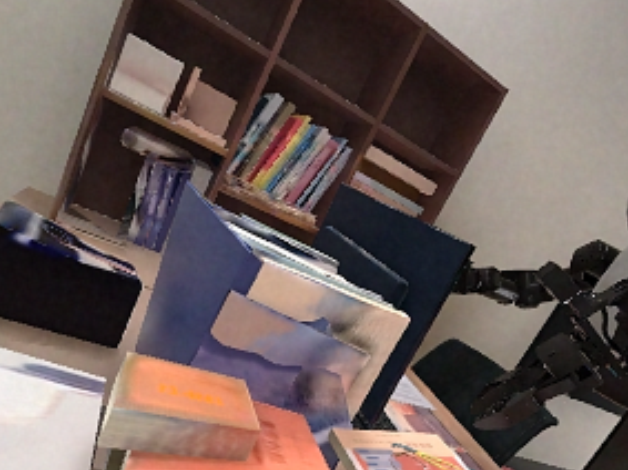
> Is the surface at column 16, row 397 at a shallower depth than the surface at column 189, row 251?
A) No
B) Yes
B)
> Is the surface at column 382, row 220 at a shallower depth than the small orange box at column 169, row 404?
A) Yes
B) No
B)
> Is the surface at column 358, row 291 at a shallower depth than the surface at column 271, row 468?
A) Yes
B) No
B)
